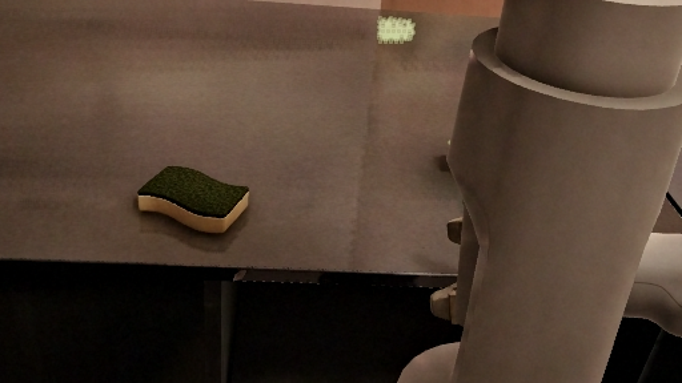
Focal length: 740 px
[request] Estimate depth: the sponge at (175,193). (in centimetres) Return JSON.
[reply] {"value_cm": 84}
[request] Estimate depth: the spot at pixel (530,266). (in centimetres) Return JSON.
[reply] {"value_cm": 38}
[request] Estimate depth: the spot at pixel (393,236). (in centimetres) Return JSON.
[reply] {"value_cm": 86}
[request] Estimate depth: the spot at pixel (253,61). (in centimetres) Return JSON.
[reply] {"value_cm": 125}
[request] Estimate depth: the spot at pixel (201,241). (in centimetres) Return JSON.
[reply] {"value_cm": 82}
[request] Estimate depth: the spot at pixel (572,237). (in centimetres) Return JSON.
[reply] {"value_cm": 37}
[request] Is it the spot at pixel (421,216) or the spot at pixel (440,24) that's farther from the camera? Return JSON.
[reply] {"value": "spot at pixel (440,24)"}
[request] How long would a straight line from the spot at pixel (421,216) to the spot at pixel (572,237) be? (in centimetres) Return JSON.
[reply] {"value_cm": 53}
